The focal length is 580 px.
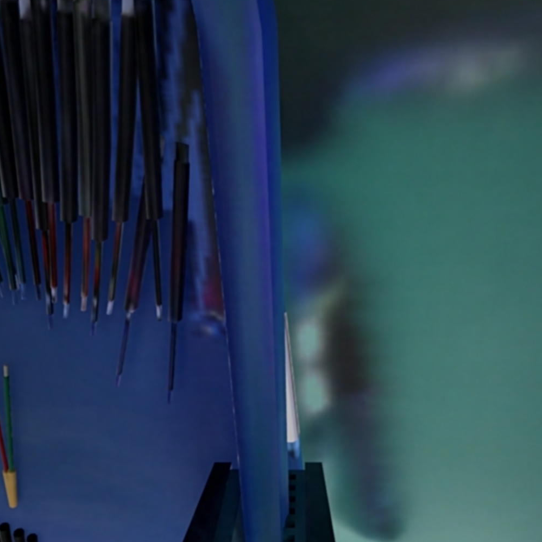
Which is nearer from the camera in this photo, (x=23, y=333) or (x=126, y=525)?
(x=23, y=333)

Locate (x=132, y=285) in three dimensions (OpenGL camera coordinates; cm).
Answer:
(-2.4, -0.3, -10.3)

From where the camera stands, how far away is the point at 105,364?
12.2 centimetres

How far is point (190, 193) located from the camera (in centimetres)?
9.5

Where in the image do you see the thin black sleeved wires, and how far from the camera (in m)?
(1, 114), 0.092 m

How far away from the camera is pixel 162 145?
89mm

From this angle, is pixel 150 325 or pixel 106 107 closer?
pixel 106 107

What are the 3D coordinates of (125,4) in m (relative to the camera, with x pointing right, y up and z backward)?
(-0.019, 0.035, -0.078)

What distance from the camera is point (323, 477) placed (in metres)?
0.113

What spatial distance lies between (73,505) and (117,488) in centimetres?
1.8

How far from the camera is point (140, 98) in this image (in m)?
0.084

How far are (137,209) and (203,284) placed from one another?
0.056ft

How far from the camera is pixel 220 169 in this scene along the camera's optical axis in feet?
0.213

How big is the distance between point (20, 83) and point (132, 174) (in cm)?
2.0

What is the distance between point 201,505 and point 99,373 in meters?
0.037

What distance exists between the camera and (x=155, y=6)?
81 mm

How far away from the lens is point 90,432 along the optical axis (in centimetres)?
13.5

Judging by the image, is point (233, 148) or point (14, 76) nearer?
point (233, 148)
